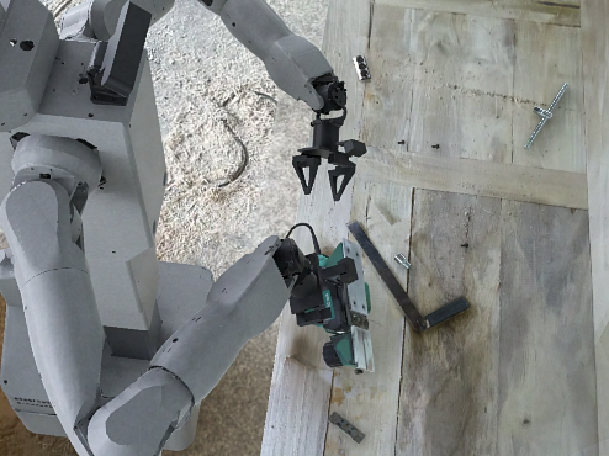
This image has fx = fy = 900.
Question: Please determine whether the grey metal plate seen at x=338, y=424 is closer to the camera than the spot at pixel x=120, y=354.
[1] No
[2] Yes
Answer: 2

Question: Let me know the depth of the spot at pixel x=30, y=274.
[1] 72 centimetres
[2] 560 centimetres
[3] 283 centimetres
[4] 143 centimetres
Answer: 4

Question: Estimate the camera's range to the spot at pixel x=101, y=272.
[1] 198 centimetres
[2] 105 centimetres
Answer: 1

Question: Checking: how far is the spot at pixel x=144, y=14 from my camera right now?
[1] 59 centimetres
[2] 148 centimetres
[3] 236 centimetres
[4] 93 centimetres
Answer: 2

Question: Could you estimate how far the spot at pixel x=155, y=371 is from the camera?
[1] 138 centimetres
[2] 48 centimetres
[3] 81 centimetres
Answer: 1

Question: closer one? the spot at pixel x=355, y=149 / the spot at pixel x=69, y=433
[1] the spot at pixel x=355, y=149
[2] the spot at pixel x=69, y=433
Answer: 2

